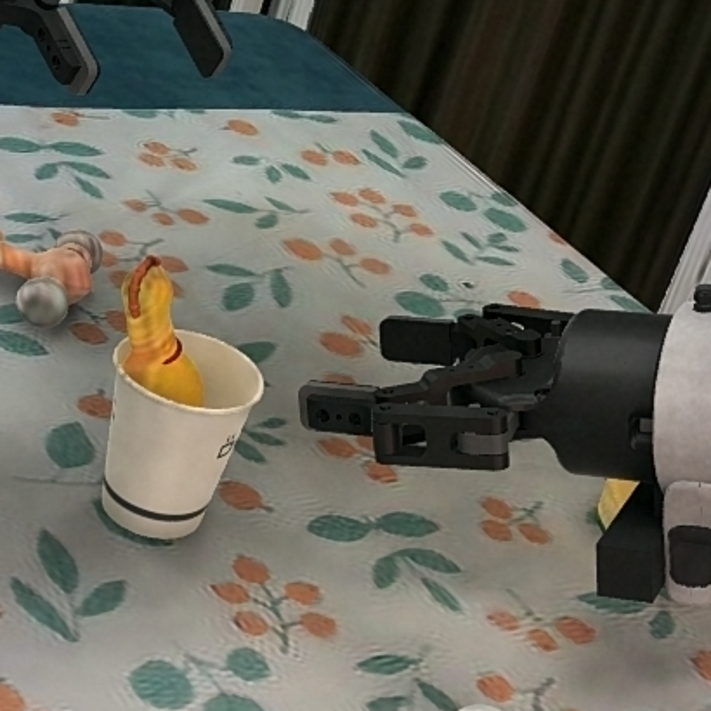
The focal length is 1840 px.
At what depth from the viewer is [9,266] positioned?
1.092m

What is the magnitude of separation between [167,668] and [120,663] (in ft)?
0.072

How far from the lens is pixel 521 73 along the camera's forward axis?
1543 millimetres

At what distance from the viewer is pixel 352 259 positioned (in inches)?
49.88

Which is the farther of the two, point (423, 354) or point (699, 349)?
point (423, 354)

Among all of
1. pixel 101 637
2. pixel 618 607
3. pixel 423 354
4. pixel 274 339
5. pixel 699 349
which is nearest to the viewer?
pixel 699 349

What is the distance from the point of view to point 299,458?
40.50 inches

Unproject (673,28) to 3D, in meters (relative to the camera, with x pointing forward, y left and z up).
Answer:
(1.407, -0.243, 0.250)

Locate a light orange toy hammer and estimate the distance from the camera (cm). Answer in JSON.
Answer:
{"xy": [51, 285], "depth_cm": 105.6}

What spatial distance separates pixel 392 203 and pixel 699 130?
241 mm

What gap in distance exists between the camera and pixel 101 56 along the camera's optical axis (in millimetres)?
1458

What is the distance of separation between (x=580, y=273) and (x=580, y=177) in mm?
166

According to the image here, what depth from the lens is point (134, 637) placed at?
0.856 m

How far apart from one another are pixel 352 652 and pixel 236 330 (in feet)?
0.981

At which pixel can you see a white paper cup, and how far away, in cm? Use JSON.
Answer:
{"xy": [188, 451], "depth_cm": 89.5}

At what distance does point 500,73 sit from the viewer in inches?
61.52

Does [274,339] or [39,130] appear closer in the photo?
[274,339]

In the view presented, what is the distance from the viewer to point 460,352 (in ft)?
2.947

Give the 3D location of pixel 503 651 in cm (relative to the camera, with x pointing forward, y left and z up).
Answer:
(92.8, -7.5, -14.9)
